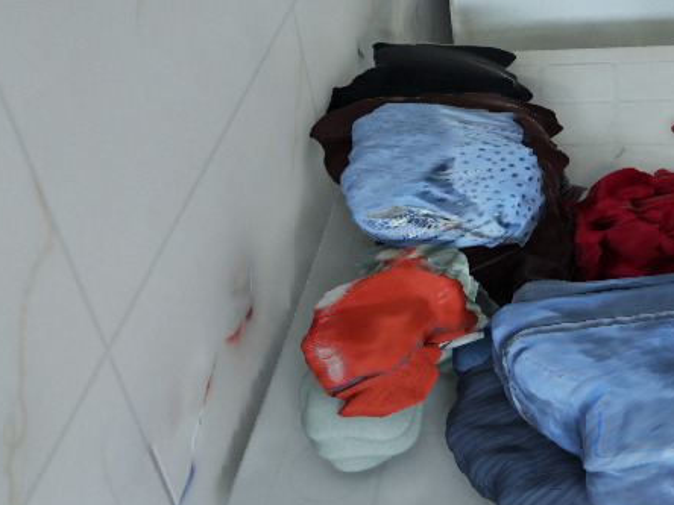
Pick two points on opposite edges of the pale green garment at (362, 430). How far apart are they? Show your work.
True span ≈ 10.1 cm
Endpoints: (300, 412), (412, 445)
Span in pixels = √((412 − 300)² + (445 − 412)²) = 117 px
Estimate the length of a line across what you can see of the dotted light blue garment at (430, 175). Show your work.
True span ≈ 20.1 cm
Endpoints: (341, 173), (544, 178)
Span in pixels = √((544 − 341)² + (178 − 173)²) = 203 px
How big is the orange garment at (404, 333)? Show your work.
True span ≈ 14.7 cm
Endpoints: (312, 371), (467, 308)
Span in pixels = √((467 − 312)² + (371 − 308)²) = 167 px
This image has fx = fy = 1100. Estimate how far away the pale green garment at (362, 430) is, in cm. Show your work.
Distance from the camera = focal length × true span / span in pixels = 1100 × 10.1 / 117 = 95.0 cm
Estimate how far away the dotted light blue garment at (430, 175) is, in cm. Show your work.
Distance from the camera = focal length × true span / span in pixels = 1100 × 20.1 / 203 = 108.9 cm
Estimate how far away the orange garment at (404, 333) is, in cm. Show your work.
Distance from the camera = focal length × true span / span in pixels = 1100 × 14.7 / 167 = 96.8 cm
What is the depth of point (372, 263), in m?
1.067
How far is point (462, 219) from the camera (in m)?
1.030
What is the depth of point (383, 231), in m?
1.059
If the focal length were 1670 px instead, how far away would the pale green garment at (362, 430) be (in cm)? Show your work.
Distance from the camera = focal length × true span / span in pixels = 1670 × 10.1 / 117 = 144.2 cm
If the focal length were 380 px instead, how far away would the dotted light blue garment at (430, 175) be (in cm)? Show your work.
Distance from the camera = focal length × true span / span in pixels = 380 × 20.1 / 203 = 37.6 cm
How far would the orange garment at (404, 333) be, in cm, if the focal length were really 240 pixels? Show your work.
Distance from the camera = focal length × true span / span in pixels = 240 × 14.7 / 167 = 21.1 cm
